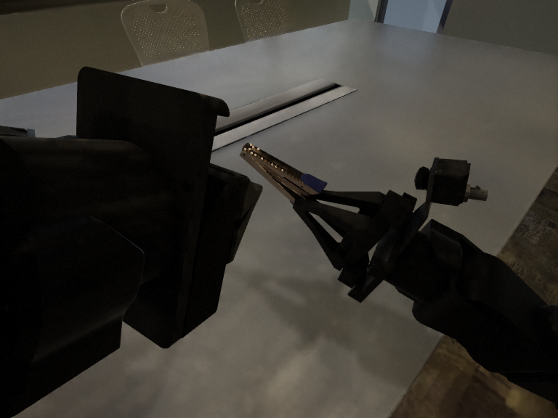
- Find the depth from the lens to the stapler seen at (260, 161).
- 11.3 inches
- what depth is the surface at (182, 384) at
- 12.3 inches
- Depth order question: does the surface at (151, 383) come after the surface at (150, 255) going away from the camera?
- yes
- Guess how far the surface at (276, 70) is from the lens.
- 41.0 inches
